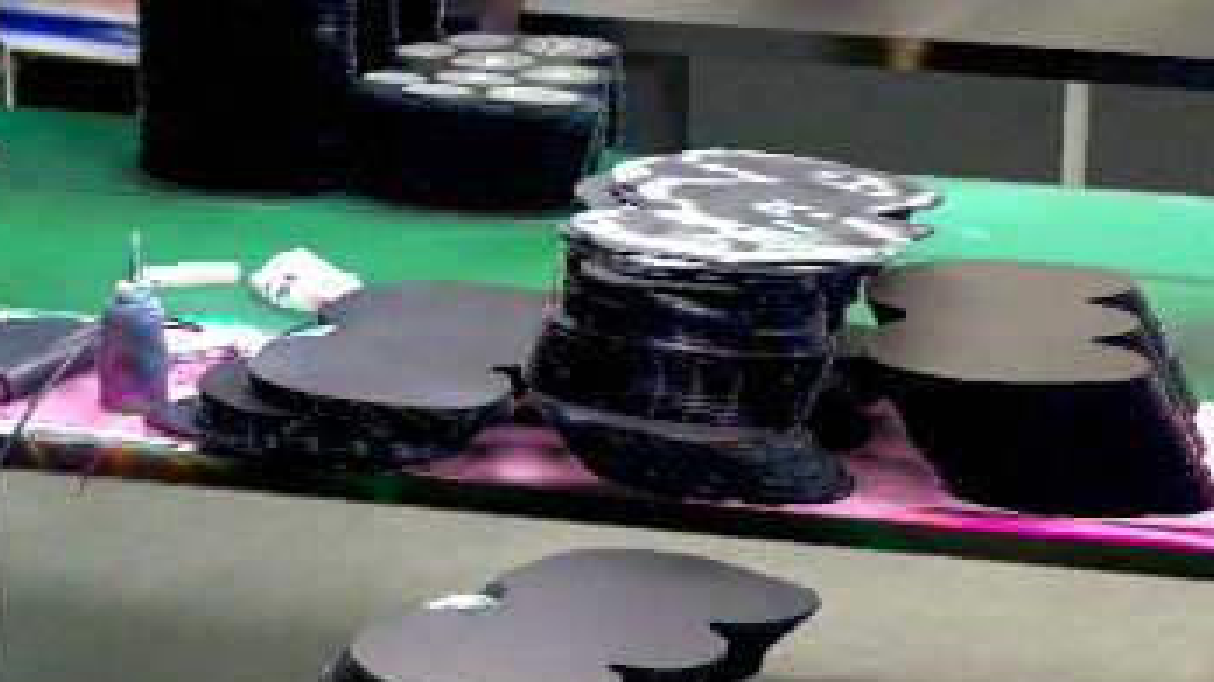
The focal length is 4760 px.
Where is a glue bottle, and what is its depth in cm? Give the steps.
Position in the image: (120, 358)
Opposite edges: (132, 305), (132, 416)
Size in the image = 416 - 305 = 111 px
Actual size ≈ 10.4 cm
Distance = focal length * actual size / size in the image = 4760 * 10.4 / 111 = 446.0 cm
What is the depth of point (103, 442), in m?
4.346
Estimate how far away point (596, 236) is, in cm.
426.0
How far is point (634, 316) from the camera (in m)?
4.227
